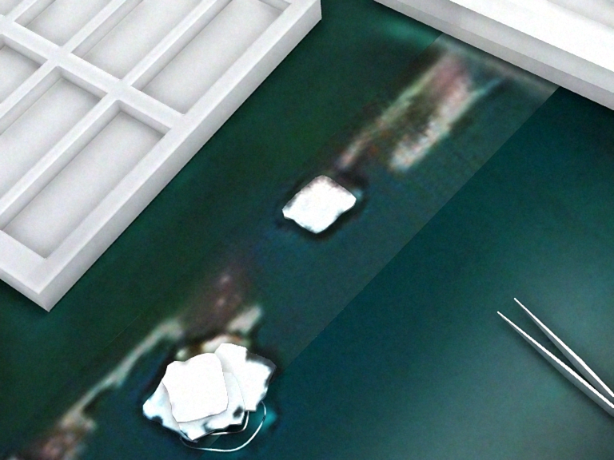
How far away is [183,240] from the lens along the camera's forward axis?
2.078ft

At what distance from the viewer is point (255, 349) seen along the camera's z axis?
590mm

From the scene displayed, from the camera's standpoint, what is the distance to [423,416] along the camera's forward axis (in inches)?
22.08

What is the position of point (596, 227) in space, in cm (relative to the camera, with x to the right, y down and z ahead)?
(17.5, -0.2, 61.8)

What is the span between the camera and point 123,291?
0.616 m

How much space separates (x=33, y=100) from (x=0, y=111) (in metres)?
0.024

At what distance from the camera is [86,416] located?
57.4 cm

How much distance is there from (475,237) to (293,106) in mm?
156

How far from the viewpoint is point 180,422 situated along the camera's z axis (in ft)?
1.838

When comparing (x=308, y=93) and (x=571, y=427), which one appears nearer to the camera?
(x=571, y=427)

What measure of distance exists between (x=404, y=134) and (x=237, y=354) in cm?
18.7

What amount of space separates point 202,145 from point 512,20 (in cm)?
21.4

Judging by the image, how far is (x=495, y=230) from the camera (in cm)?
62.2

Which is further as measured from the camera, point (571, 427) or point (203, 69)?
point (203, 69)

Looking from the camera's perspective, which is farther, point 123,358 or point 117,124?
point 117,124

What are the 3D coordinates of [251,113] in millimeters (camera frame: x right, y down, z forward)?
(-37, -78, 684)

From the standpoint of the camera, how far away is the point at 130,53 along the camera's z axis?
0.705 metres
